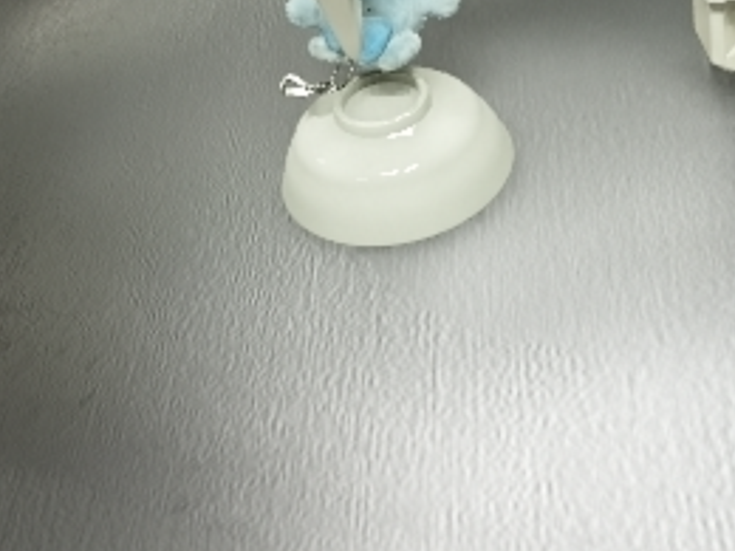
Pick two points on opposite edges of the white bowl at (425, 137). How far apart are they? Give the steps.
True size ≈ 13.0 cm
Opposite edges: (286, 156), (513, 156)
Apparent size = 513 - 286 = 227 px
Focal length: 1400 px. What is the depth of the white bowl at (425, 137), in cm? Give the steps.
Distance from the camera = focal length · true size / apparent size = 1400 · 13.0 / 227 = 80.2 cm
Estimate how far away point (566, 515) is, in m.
0.607
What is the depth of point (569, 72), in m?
0.864
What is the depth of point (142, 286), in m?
0.780
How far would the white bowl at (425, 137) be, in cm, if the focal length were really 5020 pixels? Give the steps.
Distance from the camera = focal length · true size / apparent size = 5020 · 13.0 / 227 = 287.5 cm
